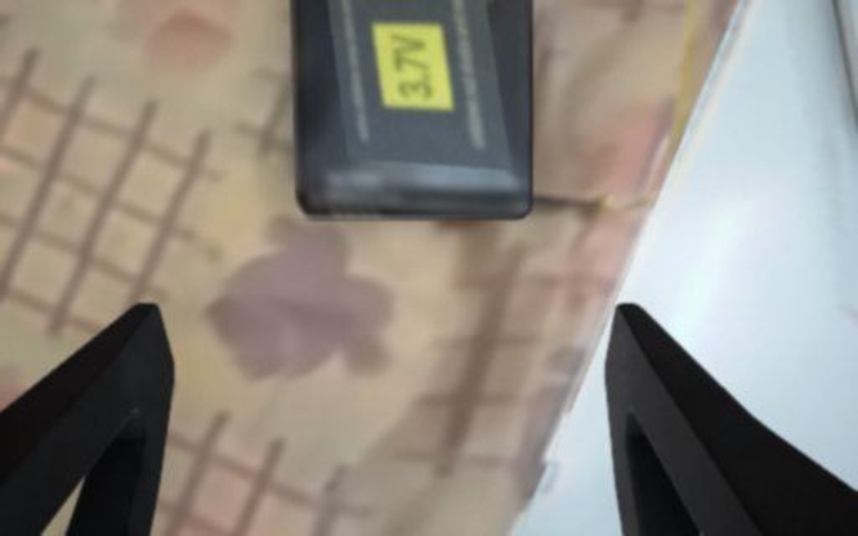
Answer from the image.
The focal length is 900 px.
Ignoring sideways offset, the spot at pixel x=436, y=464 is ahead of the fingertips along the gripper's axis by 21 millimetres.
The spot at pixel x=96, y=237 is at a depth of 185 millimetres.
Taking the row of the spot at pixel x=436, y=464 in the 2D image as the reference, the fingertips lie above it.
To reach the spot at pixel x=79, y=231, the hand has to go left.
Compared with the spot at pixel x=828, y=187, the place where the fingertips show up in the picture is lower.
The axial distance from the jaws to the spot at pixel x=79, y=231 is 54 millimetres.
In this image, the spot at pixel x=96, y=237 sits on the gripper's left.
